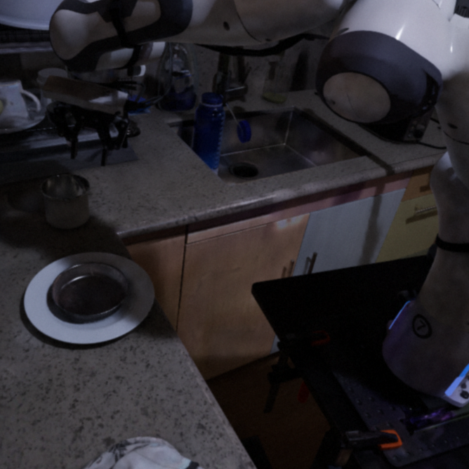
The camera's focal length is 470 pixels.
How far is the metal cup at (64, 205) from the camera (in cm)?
107.1
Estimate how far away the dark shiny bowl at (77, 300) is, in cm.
80.6
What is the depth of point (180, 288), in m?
1.256
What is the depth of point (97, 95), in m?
0.756
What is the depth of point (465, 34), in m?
0.453
